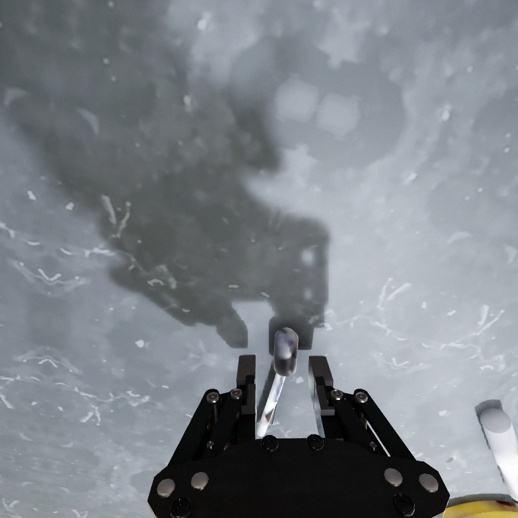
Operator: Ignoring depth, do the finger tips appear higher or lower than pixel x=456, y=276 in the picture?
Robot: lower
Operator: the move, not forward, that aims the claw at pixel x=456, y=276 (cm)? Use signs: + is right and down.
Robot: (8.1, -4.8)
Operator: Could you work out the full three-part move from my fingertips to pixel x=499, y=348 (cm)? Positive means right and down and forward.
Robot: (11.7, -0.2, 1.2)
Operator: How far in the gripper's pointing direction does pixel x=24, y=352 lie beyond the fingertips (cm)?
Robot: 1.4
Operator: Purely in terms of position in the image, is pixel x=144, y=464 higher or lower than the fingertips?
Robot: lower
